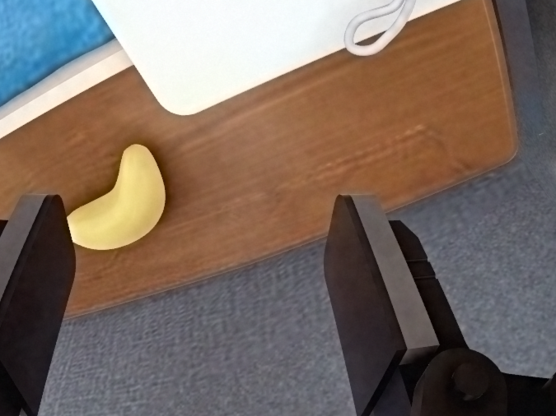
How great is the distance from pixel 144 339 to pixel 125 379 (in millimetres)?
35

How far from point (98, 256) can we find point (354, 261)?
0.911 ft

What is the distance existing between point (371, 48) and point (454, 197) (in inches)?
9.03

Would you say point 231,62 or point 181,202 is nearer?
point 231,62

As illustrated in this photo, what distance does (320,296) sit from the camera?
297 millimetres

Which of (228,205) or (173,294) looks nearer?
(228,205)

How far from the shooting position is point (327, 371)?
0.257m

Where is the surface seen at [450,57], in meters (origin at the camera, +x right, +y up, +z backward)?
(0.097, 0.079, -0.238)

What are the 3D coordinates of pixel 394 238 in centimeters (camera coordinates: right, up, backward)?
(2.0, -0.5, -7.8)

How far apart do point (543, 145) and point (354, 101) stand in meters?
0.233

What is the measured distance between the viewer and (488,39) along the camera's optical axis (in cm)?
23.1

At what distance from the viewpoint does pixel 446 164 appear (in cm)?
28.5

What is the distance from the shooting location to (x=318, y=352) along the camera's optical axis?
0.268 meters

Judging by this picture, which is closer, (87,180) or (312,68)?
(312,68)

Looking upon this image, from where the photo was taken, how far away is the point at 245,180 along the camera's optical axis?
282 millimetres

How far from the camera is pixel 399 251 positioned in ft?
0.249

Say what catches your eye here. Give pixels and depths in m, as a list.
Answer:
- yellow toy banana [138, 191]: 0.250 m

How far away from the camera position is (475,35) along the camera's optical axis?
230 millimetres
